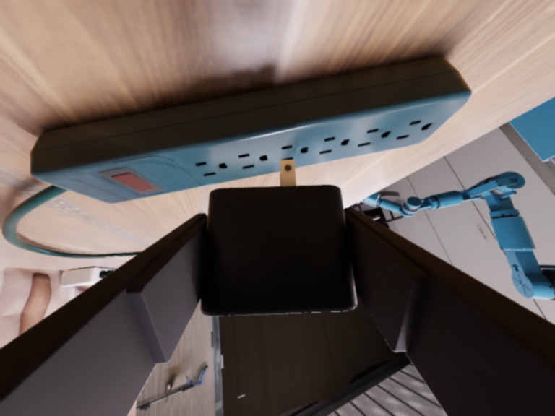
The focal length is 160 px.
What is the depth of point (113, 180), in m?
0.105
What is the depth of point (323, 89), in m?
0.098
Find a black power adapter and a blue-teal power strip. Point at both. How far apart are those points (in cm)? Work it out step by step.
Black power adapter: pixel (247, 235), depth ≈ 5.6 cm
Blue-teal power strip: pixel (185, 145), depth ≈ 9.2 cm
Offset in the image plane ≈ 6.1 cm
Depth offset = 9.2 − 5.6 = 3.6 cm
Straight-line distance = √(offset in the image plane² + depth offset²) = √(6.1² + 3.6²) = 7.1 cm
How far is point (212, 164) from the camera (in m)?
0.109
